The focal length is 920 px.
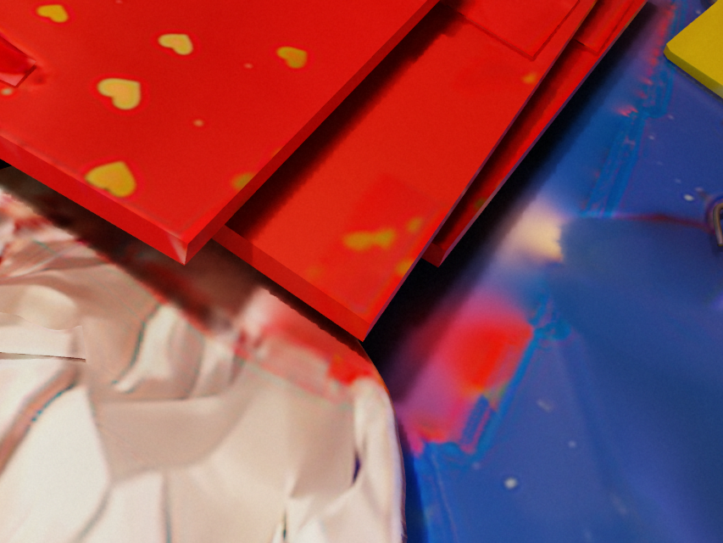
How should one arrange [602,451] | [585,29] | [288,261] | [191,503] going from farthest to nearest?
[585,29] → [602,451] → [288,261] → [191,503]

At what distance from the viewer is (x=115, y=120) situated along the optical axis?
227mm

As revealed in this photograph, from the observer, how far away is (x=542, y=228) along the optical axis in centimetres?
32.8

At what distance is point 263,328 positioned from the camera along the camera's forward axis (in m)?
0.246

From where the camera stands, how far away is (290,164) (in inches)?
10.16

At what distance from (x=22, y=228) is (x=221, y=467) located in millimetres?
79

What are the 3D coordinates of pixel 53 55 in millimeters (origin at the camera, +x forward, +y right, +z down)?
(236, -79, -55)

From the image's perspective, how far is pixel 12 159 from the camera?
0.219 metres

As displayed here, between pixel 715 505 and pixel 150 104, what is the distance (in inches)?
7.75

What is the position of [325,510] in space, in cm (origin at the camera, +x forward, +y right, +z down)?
(21.1, -0.8, 5.5)

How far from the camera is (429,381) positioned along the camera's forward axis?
0.899 feet

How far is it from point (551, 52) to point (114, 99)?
0.163 metres

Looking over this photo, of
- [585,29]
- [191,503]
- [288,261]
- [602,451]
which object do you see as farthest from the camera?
[585,29]

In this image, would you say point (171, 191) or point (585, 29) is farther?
point (585, 29)

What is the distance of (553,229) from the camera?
329mm

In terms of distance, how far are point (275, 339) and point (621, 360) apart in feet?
0.395

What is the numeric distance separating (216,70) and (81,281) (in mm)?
67

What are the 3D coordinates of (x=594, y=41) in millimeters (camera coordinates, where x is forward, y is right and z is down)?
(360, 92, -91)

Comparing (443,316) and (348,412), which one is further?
(443,316)

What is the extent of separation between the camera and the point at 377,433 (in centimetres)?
22.9

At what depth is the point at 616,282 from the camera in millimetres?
320

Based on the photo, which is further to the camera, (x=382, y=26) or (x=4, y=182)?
(x=382, y=26)

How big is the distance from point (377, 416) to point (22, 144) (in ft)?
0.354
